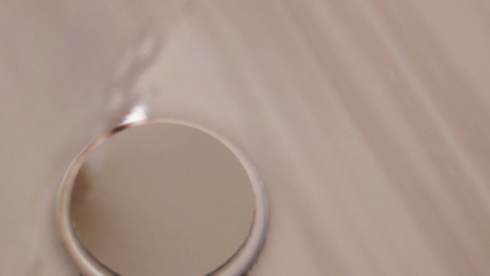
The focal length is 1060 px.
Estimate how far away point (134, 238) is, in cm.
23.3
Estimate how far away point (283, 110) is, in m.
0.264
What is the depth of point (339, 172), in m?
0.256
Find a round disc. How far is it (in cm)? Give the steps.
Position in the image: (104, 215)
Endpoints: (57, 197), (265, 197)
Size in the image = 265 − 57 = 208 px
Actual size ≈ 4.7 cm
Depth = focal length × actual size / size in the image = 1060 × 4.7 / 208 = 24.0 cm
